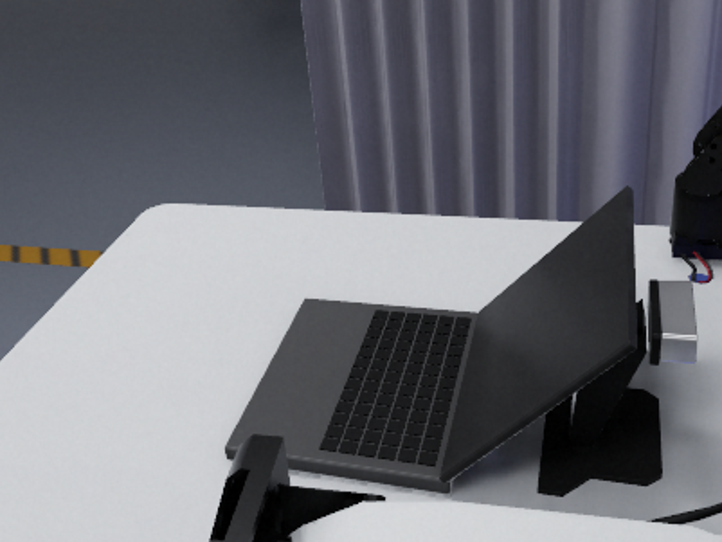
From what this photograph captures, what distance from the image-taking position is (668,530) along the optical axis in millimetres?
360

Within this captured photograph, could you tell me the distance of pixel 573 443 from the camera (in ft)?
2.27

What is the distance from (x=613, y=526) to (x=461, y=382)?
0.38 m

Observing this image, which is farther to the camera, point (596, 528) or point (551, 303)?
point (551, 303)

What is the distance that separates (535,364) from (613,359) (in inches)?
3.49

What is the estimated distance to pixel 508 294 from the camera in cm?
79.6

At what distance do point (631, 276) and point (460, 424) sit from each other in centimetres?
16.8

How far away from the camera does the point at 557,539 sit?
1.174 feet

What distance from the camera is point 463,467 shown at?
2.104 feet

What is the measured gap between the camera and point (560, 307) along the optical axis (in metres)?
0.68

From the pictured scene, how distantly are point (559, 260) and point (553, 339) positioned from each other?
11.6cm

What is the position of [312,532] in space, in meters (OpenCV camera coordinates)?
(-0.022, 0.113, 0.390)

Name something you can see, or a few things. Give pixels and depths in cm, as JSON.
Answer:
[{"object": "laptop", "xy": [438, 416], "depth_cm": 71.0}]

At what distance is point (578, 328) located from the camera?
0.63 meters

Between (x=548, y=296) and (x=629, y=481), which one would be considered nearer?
(x=629, y=481)

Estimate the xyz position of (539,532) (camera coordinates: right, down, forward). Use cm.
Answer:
(6.8, 10.1, 36.1)

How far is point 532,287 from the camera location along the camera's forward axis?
75.9 cm
